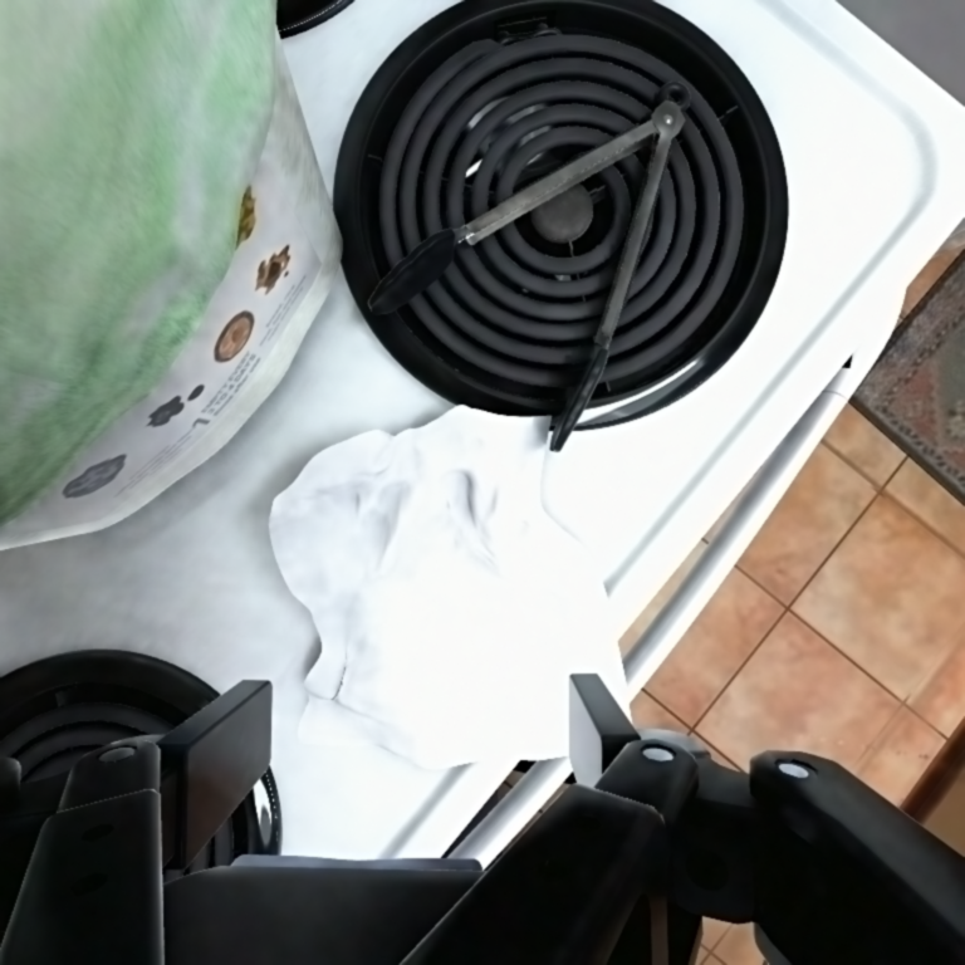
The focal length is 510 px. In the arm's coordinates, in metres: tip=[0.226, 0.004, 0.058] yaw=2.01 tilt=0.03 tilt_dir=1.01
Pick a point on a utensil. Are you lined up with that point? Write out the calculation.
Utensil: pixel (422, 263)
Where the gripper would land: (449, 606)
Error right in the image: about -0.012 m
Error up in the image: about 0.166 m
Image right, in the arm's axes = (cos(yaw), sin(yaw)) = (cos(2.01), sin(2.01)) = (-0.425, 0.905)
Image up, in the arm's axes = (-sin(yaw), cos(yaw)) = (-0.905, -0.425)
Move = error right * image right + error up * image up = -0.012 * (-0.425, 0.905) + 0.166 * (-0.905, -0.425) = (-0.145, -0.081) m
Target = tip + move = (0.226, 0.004) + (-0.145, -0.081) = (0.081, -0.077) m
Distance to move = sqrt((-0.145)^2 + (-0.081)^2) = 0.166 m
Lined up (within 0.02 m)? 0.166 >= 0.02, so no
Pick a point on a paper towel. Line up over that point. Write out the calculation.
Paper towel: pixel (451, 525)
Where the gripper would land: (449, 606)
Error right in the image: about 0.002 m
Error up in the image: about 0.041 m
Image right, in the arm's axes = (cos(yaw), sin(yaw)) = (cos(2.01), sin(2.01)) = (-0.425, 0.905)
Image up, in the arm's axes = (-sin(yaw), cos(yaw)) = (-0.905, -0.425)
Move = error right * image right + error up * image up = 0.002 * (-0.425, 0.905) + 0.041 * (-0.905, -0.425) = (-0.038, -0.016) m
Target = tip + move = (0.226, 0.004) + (-0.038, -0.016) = (0.188, -0.012) m
Distance to move = sqrt((-0.038)^2 + (-0.016)^2) = 0.041 m
Lined up to begin with (within 0.02 m)? 0.041 >= 0.02, so no
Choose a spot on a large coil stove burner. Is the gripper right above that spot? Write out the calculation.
Large coil stove burner: pixel (491, 52)
Where the gripper would land: (449, 606)
Error right in the image: about 0.021 m
Error up in the image: about 0.293 m
Image right, in the arm's axes = (cos(yaw), sin(yaw)) = (cos(2.01), sin(2.01)) = (-0.425, 0.905)
Image up, in the arm's axes = (-sin(yaw), cos(yaw)) = (-0.905, -0.425)
Move = error right * image right + error up * image up = 0.021 * (-0.425, 0.905) + 0.293 * (-0.905, -0.425) = (-0.274, -0.106) m
Target = tip + move = (0.226, 0.004) + (-0.274, -0.106) = (-0.048, -0.102) m
Distance to move = sqrt((-0.274)^2 + (-0.106)^2) = 0.294 m
Lined up (within 0.02 m)? 0.294 >= 0.02, so no
